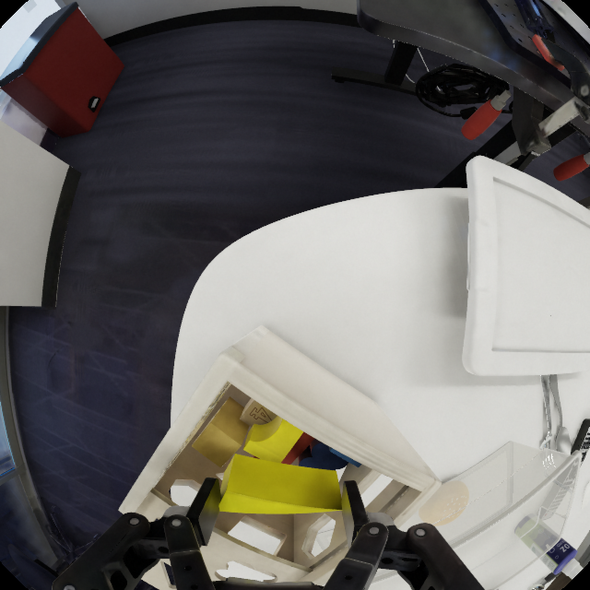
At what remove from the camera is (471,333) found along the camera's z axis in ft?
0.618

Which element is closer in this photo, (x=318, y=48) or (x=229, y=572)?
(x=229, y=572)

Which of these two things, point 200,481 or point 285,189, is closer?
point 200,481

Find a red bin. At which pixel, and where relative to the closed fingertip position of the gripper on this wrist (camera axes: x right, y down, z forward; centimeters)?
(72,81), offset (-112.8, -119.9, 62.2)

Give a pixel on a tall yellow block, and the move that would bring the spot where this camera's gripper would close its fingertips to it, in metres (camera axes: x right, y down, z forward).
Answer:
[218, 450], offset (-0.048, 0.007, 0.047)

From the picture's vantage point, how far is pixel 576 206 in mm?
191

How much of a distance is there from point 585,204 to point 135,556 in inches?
23.22

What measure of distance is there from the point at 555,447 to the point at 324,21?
81.10 inches

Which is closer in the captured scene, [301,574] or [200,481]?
[301,574]

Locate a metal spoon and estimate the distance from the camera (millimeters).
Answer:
[562, 446], 238 millimeters

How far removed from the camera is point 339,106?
3.390 feet

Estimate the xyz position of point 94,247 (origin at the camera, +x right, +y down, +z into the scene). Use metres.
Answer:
(-0.922, -0.218, 1.013)

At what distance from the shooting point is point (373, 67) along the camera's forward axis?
1044mm

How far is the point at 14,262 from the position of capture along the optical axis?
707mm

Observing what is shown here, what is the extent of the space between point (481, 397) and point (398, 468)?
22.0 centimetres

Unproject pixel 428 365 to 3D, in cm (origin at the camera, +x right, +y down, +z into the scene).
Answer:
(13.7, 7.3, 25.3)

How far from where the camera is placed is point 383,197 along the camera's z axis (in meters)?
0.259

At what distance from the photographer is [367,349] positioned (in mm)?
254

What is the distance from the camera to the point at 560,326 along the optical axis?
0.628ft

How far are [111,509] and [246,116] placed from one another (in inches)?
86.07
